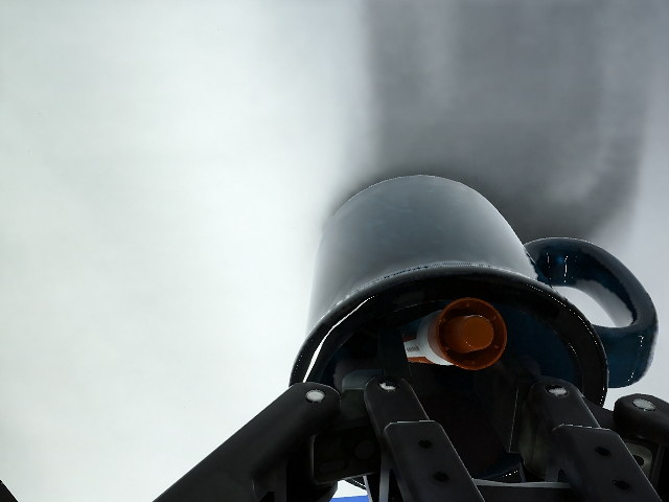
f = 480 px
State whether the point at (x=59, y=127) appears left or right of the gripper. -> Left, I think.
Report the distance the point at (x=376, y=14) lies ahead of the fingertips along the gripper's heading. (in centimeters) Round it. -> Something like 5 cm.
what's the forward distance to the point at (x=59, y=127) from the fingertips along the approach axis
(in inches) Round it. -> Around 2 in to go.
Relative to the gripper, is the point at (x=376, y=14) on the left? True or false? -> True.
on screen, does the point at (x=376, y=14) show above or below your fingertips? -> In the image, the point at (x=376, y=14) is above the fingertips.
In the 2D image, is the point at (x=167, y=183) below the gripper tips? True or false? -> False.
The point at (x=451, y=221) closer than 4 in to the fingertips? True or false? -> True.
